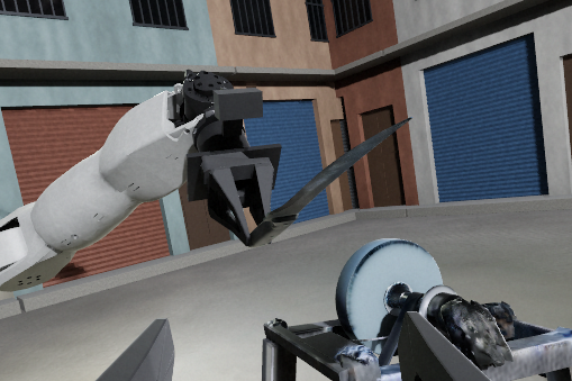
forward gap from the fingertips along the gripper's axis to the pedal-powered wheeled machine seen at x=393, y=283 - 24.6 centimeters
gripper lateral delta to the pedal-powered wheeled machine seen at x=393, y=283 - 10.9 centimeters to the right
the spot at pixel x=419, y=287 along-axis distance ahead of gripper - 25.5 centimeters
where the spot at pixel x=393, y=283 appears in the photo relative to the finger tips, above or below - above
